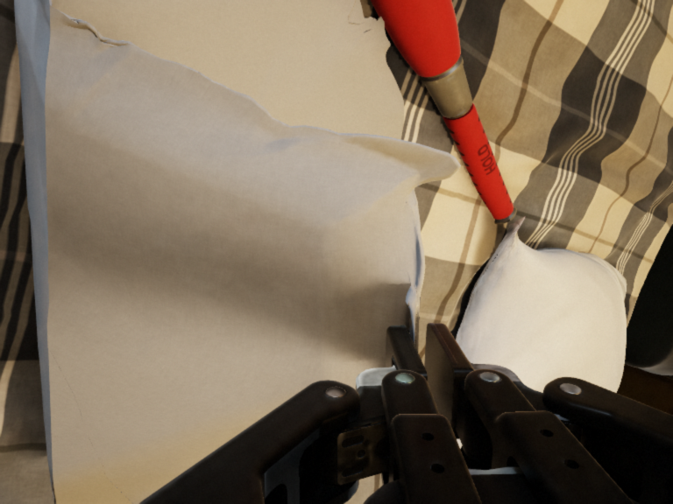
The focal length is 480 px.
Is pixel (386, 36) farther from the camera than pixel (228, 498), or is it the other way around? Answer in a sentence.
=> Pixel (386, 36), it's more distant.
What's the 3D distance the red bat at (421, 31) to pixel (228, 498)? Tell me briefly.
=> Just about 0.427 metres.
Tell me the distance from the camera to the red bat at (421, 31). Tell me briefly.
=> Close to 0.426 metres.
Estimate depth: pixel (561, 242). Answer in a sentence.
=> Its depth is about 0.735 metres.
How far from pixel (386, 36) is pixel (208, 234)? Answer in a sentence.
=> My estimate is 0.348 metres.
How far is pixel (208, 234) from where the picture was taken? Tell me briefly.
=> Somewhere near 0.182 metres.
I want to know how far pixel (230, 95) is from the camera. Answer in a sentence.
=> I'd say 0.169 metres.
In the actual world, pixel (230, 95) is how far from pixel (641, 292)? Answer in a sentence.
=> It comes to 1.613 metres.
